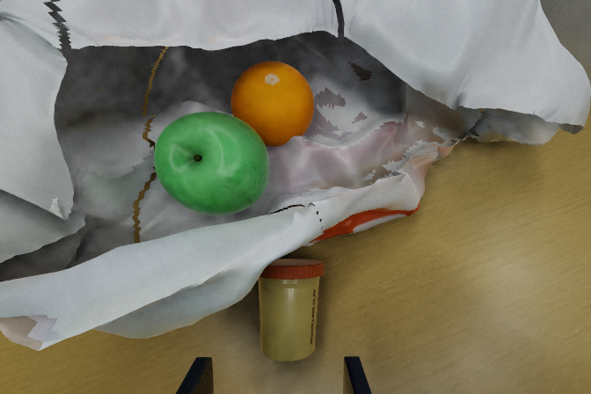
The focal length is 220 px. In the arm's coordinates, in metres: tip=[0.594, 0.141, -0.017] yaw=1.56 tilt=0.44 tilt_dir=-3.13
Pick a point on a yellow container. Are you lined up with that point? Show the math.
Yellow container: at (277, 335)
Spot straight below the gripper: (284, 347)
Offset right in the image ~ -0.005 m
Offset up in the image ~ 0.006 m
Image right, in the arm's axes = (cos(yaw), sin(yaw)) = (cos(1.56), sin(1.56)) = (0.011, 1.000)
Image up, in the arm's axes = (-sin(yaw), cos(yaw)) = (-1.000, 0.011)
Move = offset right * image right + offset up * image up = -0.005 * (0.011, 1.000) + 0.006 * (-1.000, 0.011) = (-0.006, -0.005) m
New position = tip + move = (0.594, 0.141) + (-0.006, -0.005) = (0.588, 0.136) m
Distance to move = sqrt((-0.006)**2 + (-0.005)**2) = 0.008 m
Lined up (within 0.02 m)? 0.008 < 0.02, so yes
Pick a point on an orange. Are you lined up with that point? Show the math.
Orange: at (291, 105)
Spot straight below the gripper: (284, 347)
Offset right in the image ~ 0.002 m
Offset up in the image ~ 0.168 m
Image right, in the arm's axes = (cos(yaw), sin(yaw)) = (cos(1.56), sin(1.56)) = (0.011, 1.000)
Image up, in the arm's axes = (-sin(yaw), cos(yaw)) = (-1.000, 0.011)
Move = offset right * image right + offset up * image up = 0.002 * (0.011, 1.000) + 0.168 * (-1.000, 0.011) = (-0.168, 0.004) m
New position = tip + move = (0.594, 0.141) + (-0.168, 0.004) = (0.426, 0.145) m
Distance to move = sqrt((-0.168)**2 + 0.004**2) = 0.168 m
Lined up (within 0.02 m)? 0.168 >= 0.02, so no
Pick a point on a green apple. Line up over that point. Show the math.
Green apple: at (207, 152)
Spot straight below the gripper: (284, 347)
Offset right in the image ~ -0.050 m
Offset up in the image ~ 0.114 m
Image right, in the arm's axes = (cos(yaw), sin(yaw)) = (cos(1.56), sin(1.56)) = (0.011, 1.000)
Image up, in the arm's axes = (-sin(yaw), cos(yaw)) = (-1.000, 0.011)
Move = offset right * image right + offset up * image up = -0.050 * (0.011, 1.000) + 0.114 * (-1.000, 0.011) = (-0.115, -0.049) m
New position = tip + move = (0.594, 0.141) + (-0.115, -0.049) = (0.479, 0.092) m
Distance to move = sqrt((-0.115)**2 + (-0.049)**2) = 0.125 m
Already lined up (within 0.02 m)? 0.125 >= 0.02, so no
